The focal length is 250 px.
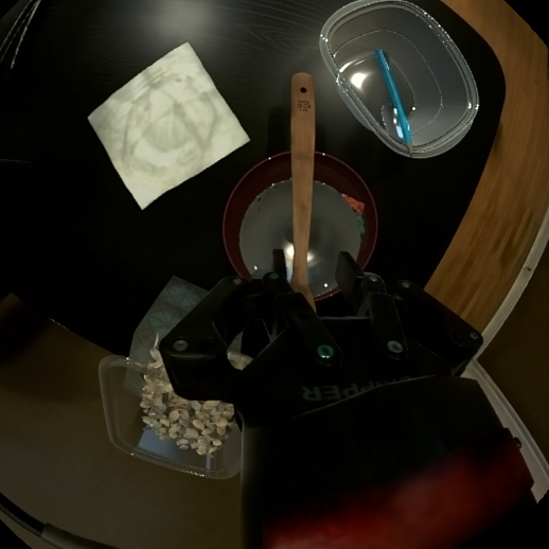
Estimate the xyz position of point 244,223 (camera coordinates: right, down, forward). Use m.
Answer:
(-0.030, -0.052, 0.248)

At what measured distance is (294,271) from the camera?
0.247 meters

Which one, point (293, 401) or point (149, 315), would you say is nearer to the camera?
point (293, 401)

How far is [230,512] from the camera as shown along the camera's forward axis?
0.244m

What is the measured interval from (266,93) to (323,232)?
0.588 feet

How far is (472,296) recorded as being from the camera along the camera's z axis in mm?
1225

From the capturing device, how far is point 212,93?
227mm

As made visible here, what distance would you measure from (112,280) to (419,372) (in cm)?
38.9

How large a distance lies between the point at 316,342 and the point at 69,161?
39.0cm

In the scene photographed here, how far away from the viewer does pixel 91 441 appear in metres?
0.238

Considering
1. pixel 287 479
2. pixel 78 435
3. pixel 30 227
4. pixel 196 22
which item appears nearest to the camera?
pixel 287 479

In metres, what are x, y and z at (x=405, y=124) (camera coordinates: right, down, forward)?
(0.123, -0.137, 0.180)

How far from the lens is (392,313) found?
9.5 centimetres

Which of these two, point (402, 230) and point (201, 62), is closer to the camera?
point (201, 62)

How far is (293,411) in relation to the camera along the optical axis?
0.062 metres

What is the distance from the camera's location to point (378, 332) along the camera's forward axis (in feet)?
0.279

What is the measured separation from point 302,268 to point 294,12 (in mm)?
319
